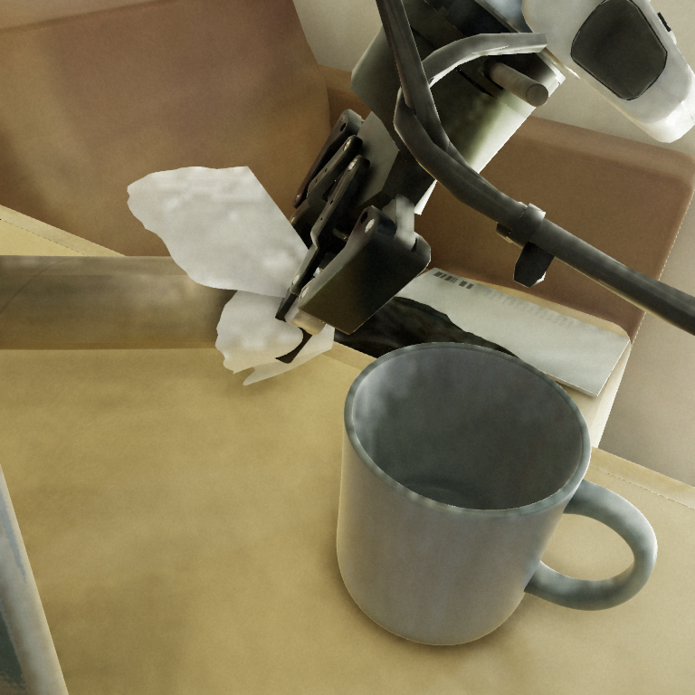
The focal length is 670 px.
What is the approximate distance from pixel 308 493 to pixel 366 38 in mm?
977

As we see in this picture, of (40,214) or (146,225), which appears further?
(40,214)

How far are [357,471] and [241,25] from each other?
83.2cm

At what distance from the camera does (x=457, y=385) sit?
279 mm

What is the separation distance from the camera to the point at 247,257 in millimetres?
309

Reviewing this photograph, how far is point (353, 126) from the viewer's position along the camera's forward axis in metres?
0.34

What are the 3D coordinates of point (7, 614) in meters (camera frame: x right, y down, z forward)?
(-0.043, 0.034, 0.085)

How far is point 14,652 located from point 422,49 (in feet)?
0.77

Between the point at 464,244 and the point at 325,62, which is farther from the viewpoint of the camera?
the point at 325,62

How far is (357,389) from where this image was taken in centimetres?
24.5

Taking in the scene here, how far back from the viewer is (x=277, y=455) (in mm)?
328

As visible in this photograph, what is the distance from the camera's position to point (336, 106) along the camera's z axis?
1.04 metres

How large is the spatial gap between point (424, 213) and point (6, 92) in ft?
2.04

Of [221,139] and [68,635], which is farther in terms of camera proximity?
[221,139]

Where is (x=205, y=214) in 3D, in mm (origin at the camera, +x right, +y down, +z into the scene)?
(-65, -61, 304)

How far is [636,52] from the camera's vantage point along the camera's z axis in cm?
21.9

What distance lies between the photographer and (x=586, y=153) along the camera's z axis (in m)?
0.90
